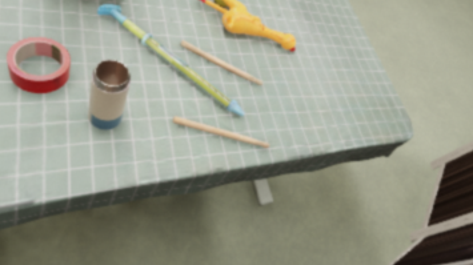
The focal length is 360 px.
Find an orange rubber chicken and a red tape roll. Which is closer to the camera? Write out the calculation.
Orange rubber chicken: pixel (244, 20), depth: about 97.7 cm
Red tape roll: pixel (33, 87), depth: about 69.1 cm
Comparison: 69.1 < 97.7
Closer to the camera: red tape roll
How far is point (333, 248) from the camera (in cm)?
165.1
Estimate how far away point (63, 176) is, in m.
0.656
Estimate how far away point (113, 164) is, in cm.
70.4
